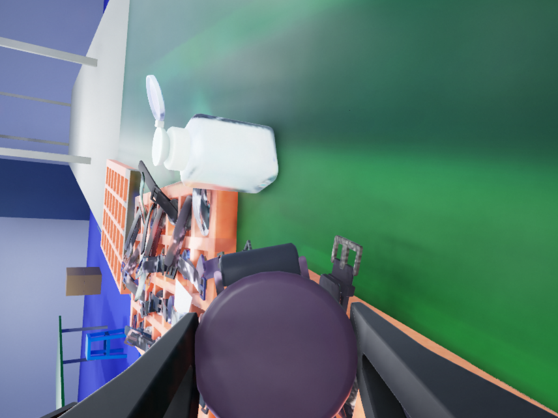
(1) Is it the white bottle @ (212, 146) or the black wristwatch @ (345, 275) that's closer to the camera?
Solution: the black wristwatch
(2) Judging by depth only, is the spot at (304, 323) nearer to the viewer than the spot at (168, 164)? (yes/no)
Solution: yes
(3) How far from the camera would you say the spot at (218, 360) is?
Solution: about 101 mm
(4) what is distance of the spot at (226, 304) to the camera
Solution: about 103 mm
